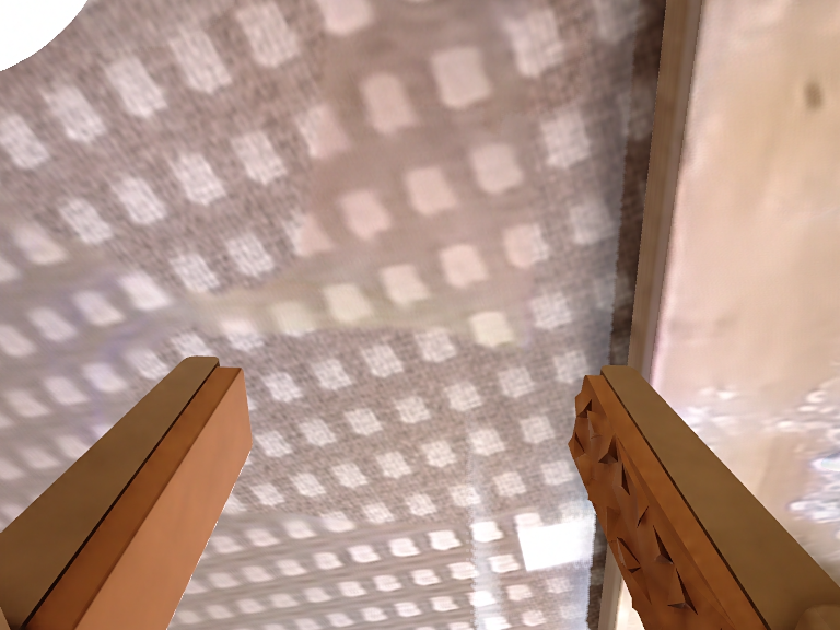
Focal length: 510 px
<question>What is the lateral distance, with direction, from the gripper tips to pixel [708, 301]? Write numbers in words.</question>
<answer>right seventy-six millimetres</answer>
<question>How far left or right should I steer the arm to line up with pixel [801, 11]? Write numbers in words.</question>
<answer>right seventy-four millimetres</answer>
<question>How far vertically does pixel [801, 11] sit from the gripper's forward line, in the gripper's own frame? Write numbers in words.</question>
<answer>up fifty-one millimetres</answer>
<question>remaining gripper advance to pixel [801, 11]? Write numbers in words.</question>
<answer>fifty-seven millimetres</answer>
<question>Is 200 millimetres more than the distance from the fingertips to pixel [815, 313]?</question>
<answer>yes</answer>
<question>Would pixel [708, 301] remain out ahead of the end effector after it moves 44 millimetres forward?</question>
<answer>yes</answer>
